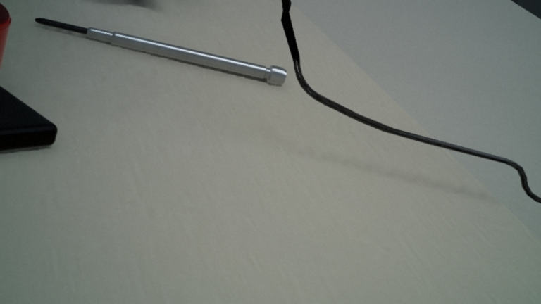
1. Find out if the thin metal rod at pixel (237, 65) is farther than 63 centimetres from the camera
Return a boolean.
False
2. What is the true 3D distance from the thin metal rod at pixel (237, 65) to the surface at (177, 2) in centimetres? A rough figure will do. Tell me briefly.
Looks like 11 centimetres.
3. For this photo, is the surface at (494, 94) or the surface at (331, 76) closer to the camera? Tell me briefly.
The surface at (331, 76).
